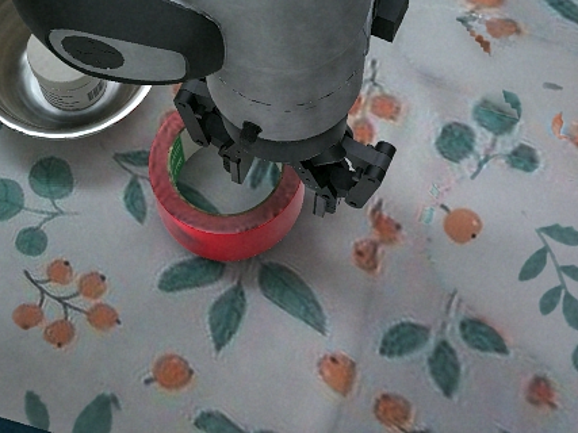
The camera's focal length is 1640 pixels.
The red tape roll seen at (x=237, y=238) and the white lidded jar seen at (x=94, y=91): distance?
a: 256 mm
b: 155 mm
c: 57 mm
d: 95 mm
b
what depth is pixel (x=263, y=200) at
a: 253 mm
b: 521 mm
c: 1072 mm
c
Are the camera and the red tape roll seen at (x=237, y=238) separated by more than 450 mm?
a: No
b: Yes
b
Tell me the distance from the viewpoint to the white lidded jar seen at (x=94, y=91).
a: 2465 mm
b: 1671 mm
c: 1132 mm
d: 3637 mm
c
